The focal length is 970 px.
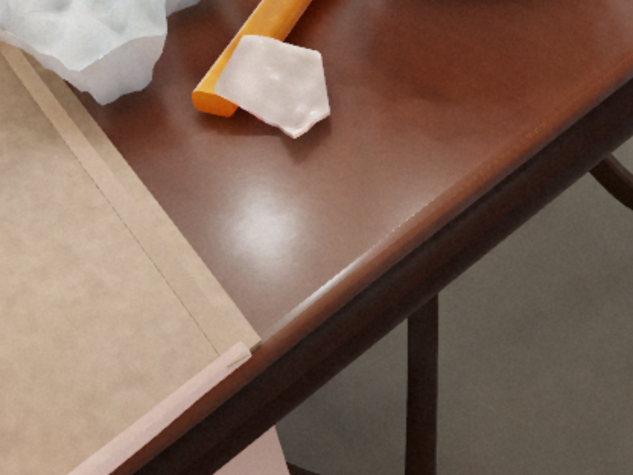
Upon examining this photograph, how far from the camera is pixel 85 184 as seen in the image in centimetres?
30.3

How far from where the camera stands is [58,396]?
24.7 cm

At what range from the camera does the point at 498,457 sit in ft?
3.674

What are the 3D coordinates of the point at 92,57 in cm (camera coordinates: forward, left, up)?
(31.5, 7.4, 6.0)

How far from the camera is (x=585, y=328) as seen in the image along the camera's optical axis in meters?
1.231

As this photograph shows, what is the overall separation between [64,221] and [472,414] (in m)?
0.928

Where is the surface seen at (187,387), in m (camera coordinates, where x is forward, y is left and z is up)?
(0.244, 0.032, -0.037)

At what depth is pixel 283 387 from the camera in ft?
0.840

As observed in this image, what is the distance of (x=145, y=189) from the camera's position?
29.9 centimetres

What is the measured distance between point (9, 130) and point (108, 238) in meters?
0.071

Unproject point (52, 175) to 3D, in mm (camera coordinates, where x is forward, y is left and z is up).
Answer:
(308, 85, 20)

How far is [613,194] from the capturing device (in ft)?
4.098

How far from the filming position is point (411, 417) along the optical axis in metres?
1.095

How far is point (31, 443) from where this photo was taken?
0.782ft
